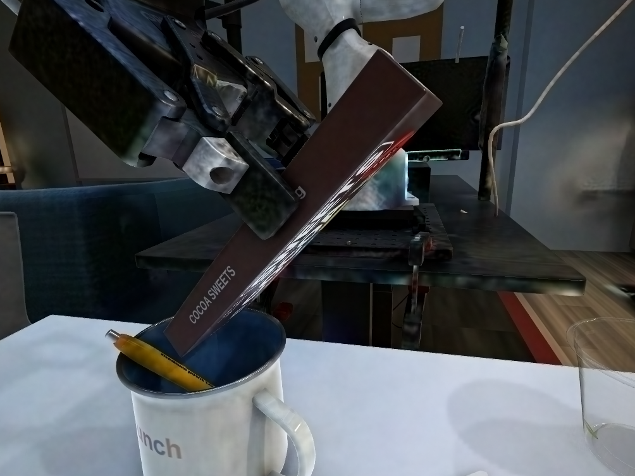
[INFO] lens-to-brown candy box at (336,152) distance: 0.13m
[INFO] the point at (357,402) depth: 0.29m
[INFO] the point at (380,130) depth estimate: 0.12m
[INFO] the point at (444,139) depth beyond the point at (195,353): 0.69m
